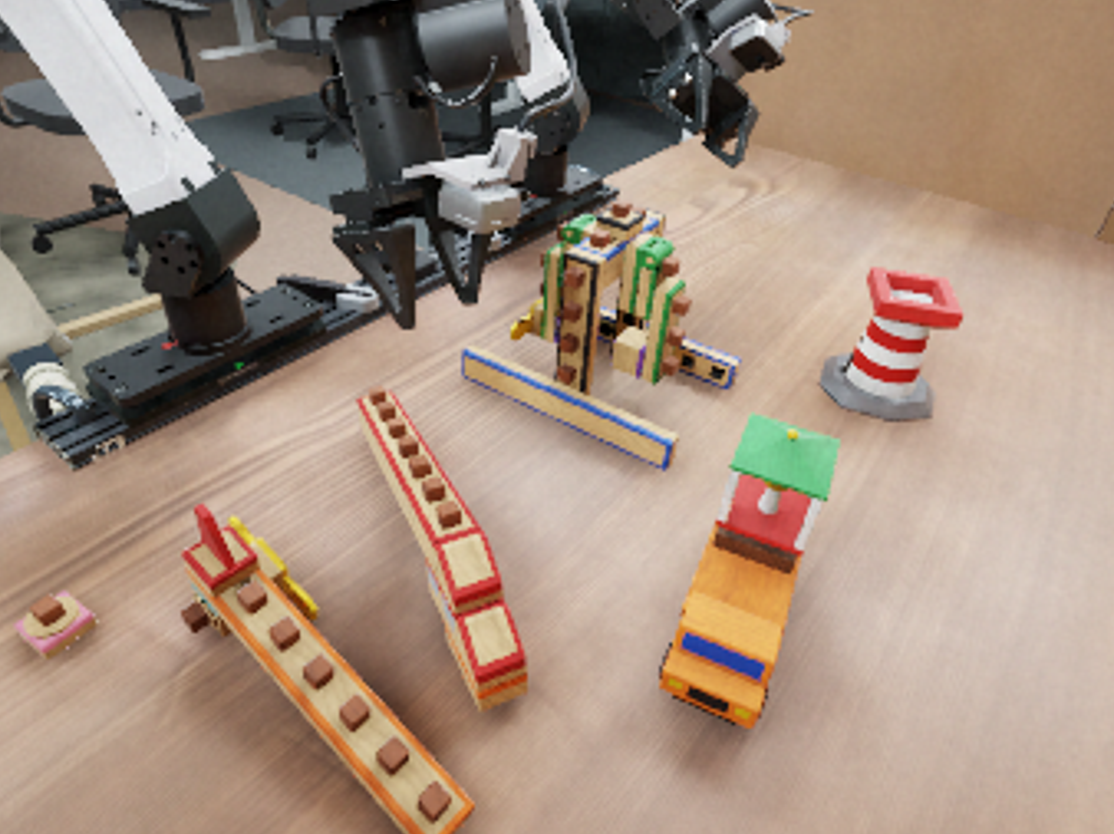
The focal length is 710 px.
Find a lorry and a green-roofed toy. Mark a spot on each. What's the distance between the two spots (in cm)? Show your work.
Lorry: at (726, 598), depth ≈ 47.0 cm
Green-roofed toy: at (786, 515), depth ≈ 49.5 cm
Offset in the image plane ≈ 6.9 cm
Depth offset = 49.5 - 47.0 = 2.5 cm
Total distance = √(offset in the image plane² + depth offset²) = √(6.9² + 2.5²) = 7.3 cm
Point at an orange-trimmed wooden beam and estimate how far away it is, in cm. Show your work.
Pixel: (301, 677)
Edge pixels: (239, 583), (451, 833)
Span in the image = √((451 - 239)² + (833 - 583)²) = 328 px
True span ≈ 18.5 cm
Depth = focal length × true span / span in the image = 710 × 18.5 / 328 = 40.0 cm
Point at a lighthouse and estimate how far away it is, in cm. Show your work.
Pixel: (914, 304)
Edge pixels: (870, 415), (914, 273)
Span in the image = √((914 - 870)² + (415 - 273)²) = 149 px
True span ≈ 14.2 cm
Depth = focal length × true span / span in the image = 710 × 14.2 / 149 = 67.7 cm
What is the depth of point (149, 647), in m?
0.450
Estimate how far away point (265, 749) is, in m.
0.405
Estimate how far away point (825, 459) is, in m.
0.461
